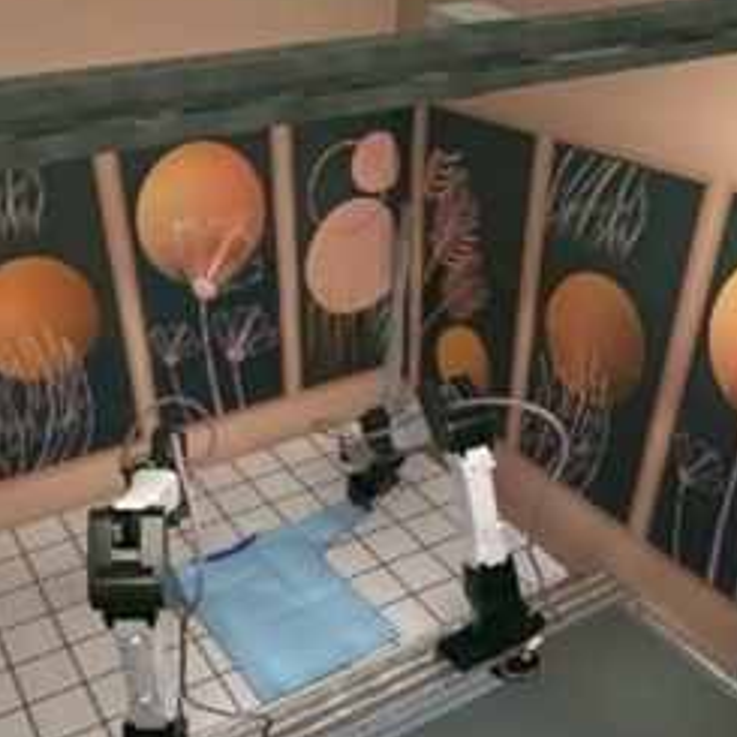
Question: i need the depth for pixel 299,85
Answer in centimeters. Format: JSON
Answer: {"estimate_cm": 61}

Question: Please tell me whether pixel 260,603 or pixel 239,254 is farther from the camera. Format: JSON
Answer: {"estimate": "pixel 239,254"}

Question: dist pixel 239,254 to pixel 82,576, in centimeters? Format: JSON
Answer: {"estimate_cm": 72}

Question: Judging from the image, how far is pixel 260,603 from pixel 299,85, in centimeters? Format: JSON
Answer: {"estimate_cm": 113}

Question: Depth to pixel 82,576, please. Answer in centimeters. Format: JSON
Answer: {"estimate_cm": 161}

